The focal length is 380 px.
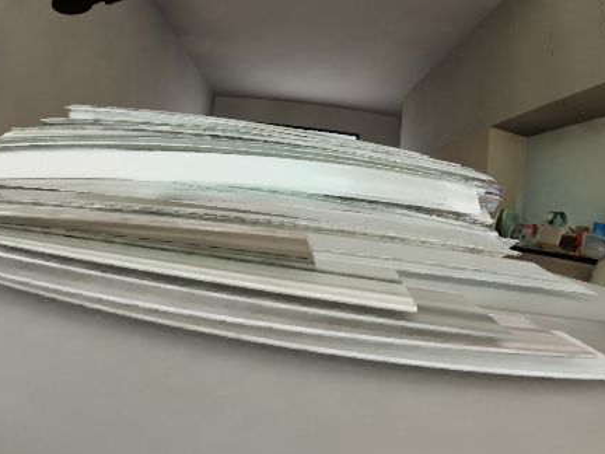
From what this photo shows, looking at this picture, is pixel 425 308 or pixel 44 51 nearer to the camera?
pixel 425 308

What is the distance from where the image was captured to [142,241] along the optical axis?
8.1 cm

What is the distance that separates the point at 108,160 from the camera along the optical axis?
0.916ft

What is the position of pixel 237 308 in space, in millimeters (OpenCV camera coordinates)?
(-11, 14, 63)

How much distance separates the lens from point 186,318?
2.36 inches

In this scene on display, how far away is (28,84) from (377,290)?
2.324 meters

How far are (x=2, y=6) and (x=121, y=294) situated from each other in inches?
85.32

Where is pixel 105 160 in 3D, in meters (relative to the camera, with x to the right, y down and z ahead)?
(-0.162, -0.059, 0.279)

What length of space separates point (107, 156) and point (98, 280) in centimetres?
25.2

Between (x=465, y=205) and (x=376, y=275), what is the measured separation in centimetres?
27.8

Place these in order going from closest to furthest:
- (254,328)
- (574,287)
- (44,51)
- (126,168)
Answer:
(254,328) < (574,287) < (126,168) < (44,51)

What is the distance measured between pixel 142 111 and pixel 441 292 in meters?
0.464

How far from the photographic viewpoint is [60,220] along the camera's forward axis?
0.206 ft

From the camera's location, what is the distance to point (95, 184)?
0.916ft

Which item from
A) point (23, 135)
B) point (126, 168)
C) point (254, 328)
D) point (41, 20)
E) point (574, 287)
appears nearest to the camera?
point (254, 328)

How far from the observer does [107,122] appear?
14.62 inches

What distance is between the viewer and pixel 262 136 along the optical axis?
14.99 inches

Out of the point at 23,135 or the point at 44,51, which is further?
the point at 44,51

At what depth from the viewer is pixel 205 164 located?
0.953 ft

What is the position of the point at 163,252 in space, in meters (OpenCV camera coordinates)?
(-0.028, 0.005, 0.072)

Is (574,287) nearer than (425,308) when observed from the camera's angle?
No

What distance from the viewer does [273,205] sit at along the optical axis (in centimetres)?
28.9

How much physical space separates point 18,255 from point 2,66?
211.2cm
